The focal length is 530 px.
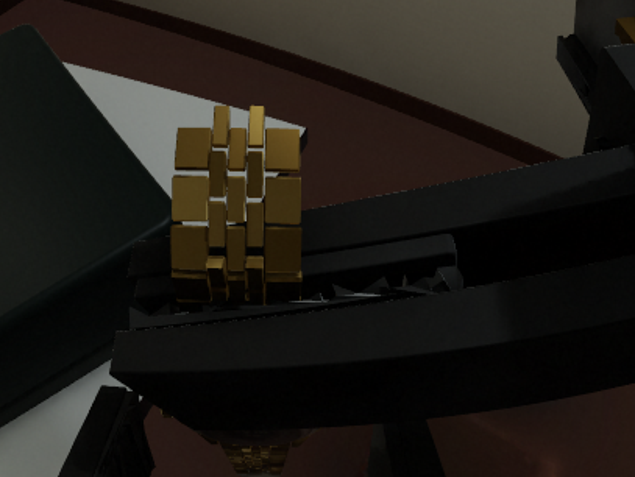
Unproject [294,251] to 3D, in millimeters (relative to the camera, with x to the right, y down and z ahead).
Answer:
(-3, 2, 63)

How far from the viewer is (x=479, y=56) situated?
1.506 m

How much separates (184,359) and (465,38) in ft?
5.311

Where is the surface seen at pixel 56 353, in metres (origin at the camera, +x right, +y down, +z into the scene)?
(-0.212, 0.098, 0.390)

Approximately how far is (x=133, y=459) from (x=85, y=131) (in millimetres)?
405

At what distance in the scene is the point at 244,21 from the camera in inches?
73.54

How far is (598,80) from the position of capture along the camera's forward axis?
0.257ft

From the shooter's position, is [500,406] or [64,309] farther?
[64,309]

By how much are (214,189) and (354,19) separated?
1732 millimetres

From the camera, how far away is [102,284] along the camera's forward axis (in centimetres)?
37.5

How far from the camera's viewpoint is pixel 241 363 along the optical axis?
0.062 metres

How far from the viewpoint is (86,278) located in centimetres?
36.1

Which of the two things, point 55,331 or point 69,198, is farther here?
point 69,198

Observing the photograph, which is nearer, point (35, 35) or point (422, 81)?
point (35, 35)

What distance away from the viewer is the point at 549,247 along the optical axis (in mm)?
71

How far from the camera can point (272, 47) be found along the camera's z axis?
1896mm
